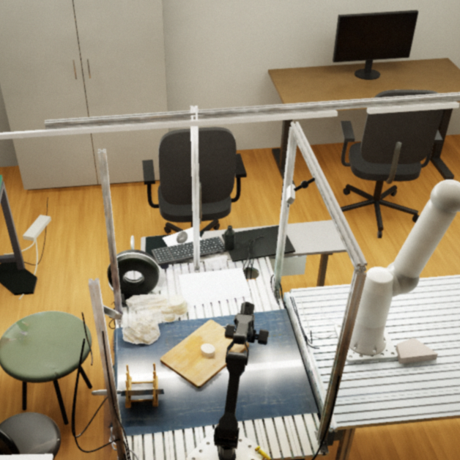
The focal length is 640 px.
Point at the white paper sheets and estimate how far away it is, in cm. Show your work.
Position in the image: (193, 291)
Opposite edges: (181, 288), (245, 279)
Size in the image = √((245 − 181)² + (288 − 279)²) = 65 px
Real size ≈ 33.0 cm
Distance = focal length × real size / size in the image = 640 × 33.0 / 65 = 324.9 cm
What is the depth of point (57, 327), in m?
3.360
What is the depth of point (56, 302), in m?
4.187
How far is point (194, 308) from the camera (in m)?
3.049
